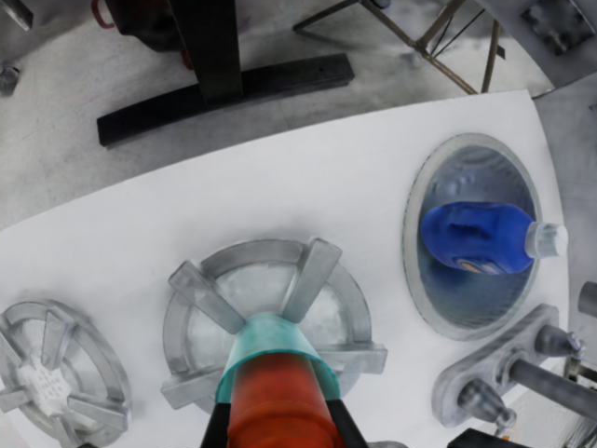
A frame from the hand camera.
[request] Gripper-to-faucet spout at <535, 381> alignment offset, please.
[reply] Slide 20.1 centimetres right and 4.7 centimetres down.
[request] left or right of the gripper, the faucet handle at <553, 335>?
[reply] Should be right.
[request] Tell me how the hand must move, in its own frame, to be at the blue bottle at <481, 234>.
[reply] 14.4 centimetres right, 6.9 centimetres up and 6.8 centimetres forward in the gripper frame.
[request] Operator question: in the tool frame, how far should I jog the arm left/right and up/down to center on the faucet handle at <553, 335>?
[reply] The sideways and vertical offset from the gripper's axis to the faucet handle at <553, 335> is 24.6 centimetres right and 2.3 centimetres down.
